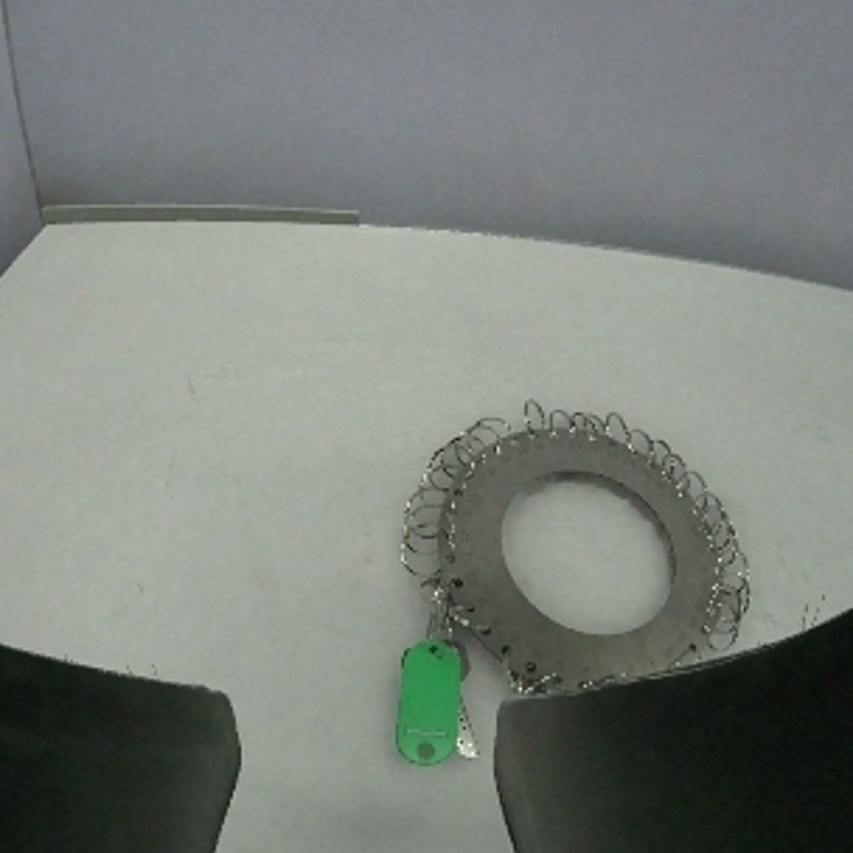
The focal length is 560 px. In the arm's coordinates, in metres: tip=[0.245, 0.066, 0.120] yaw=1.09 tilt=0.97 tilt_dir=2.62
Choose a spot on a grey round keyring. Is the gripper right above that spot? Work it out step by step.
Grey round keyring: at (691, 610)
Spot straight below the gripper: (343, 779)
Error right in the picture ≈ 0.148 m
Error up in the picture ≈ 0.058 m
Picture right, in the arm's axes = (cos(yaw), sin(yaw)) = (cos(1.09), sin(1.09)) = (0.462, 0.887)
Picture up, in the arm's axes = (-sin(yaw), cos(yaw)) = (-0.887, 0.462)
Move = error right · picture right + error up · picture up = 0.148 · (0.462, 0.887) + 0.058 · (-0.887, 0.462) = (0.017, 0.158) m
Target = tip + move = (0.245, 0.066) + (0.017, 0.158) = (0.262, 0.224) m
Distance to move = √(0.017² + 0.158²) = 0.159 m
Lined up (within 0.02 m)? 0.159 ≥ 0.02, so no
